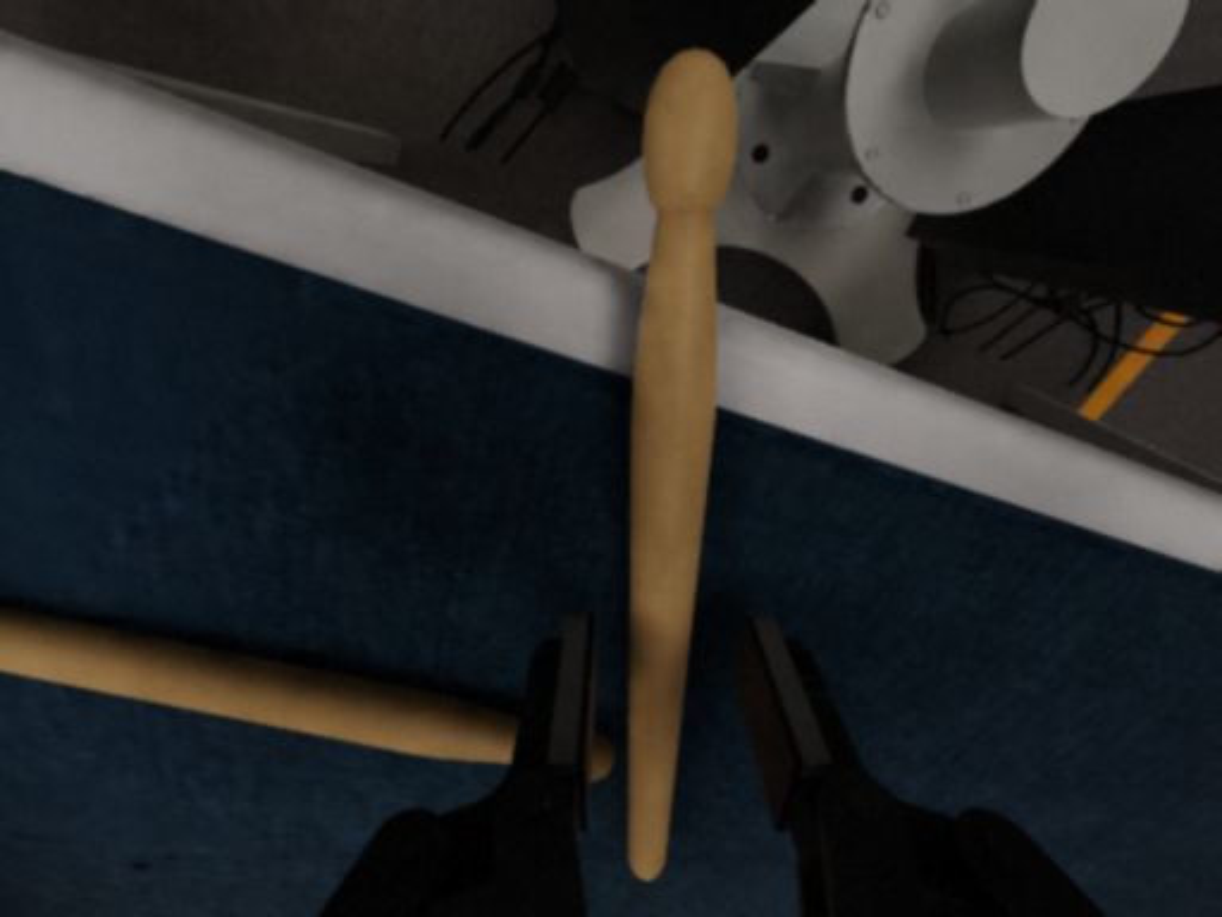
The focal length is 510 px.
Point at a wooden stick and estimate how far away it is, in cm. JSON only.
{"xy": [667, 376], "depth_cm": 8.9}
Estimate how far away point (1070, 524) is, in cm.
12.6
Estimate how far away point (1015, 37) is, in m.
0.306
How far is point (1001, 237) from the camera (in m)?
0.556
